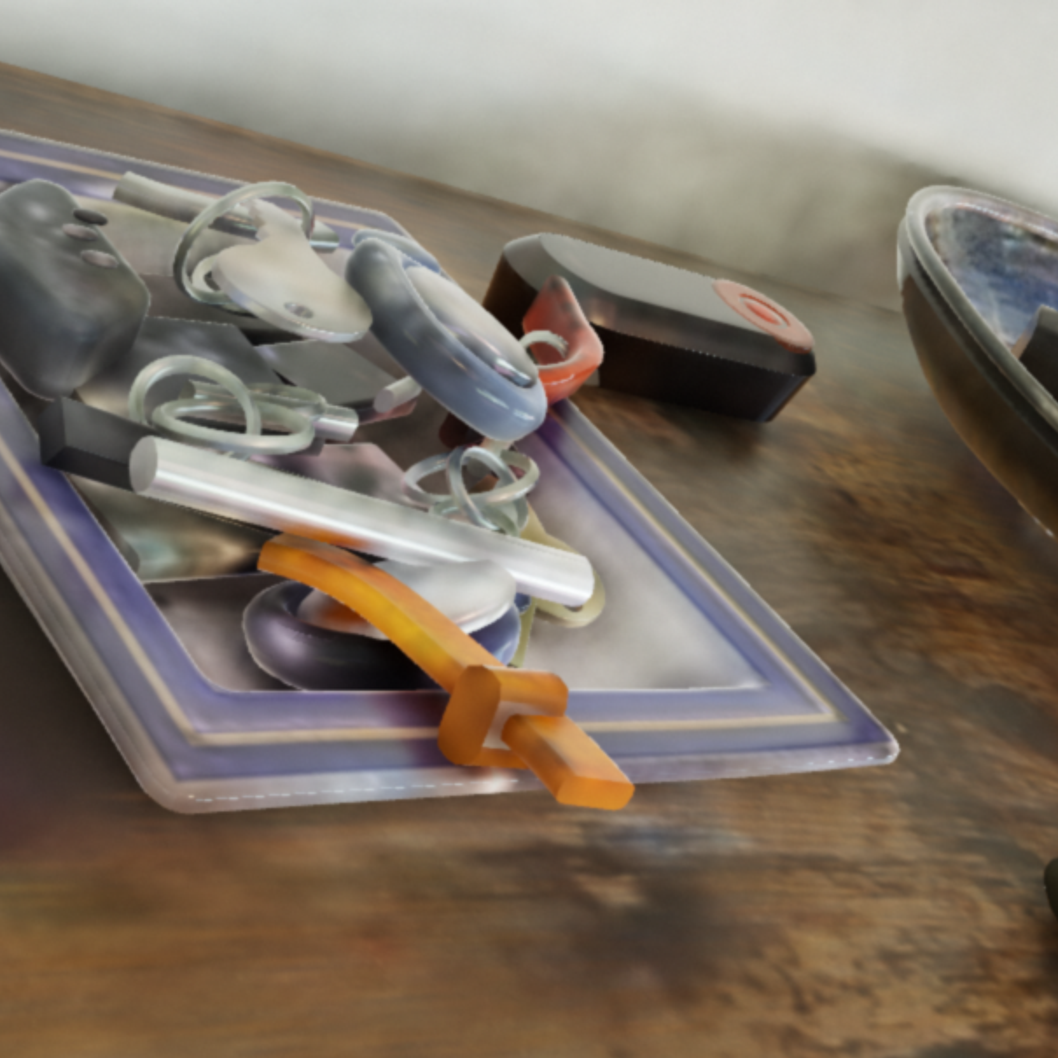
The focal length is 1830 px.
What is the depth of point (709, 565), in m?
0.314
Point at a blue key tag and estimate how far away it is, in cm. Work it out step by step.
Pixel: (387, 271)
Edges: (353, 248), (535, 430)
Size in the image = √((535 - 353)² + (430 - 248)²) = 257 px
Actual size ≈ 3.9 cm
Depth = focal length · actual size / size in the image = 1830 · 3.9 / 257 = 27.8 cm
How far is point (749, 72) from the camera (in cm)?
53.1
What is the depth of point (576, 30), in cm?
49.3
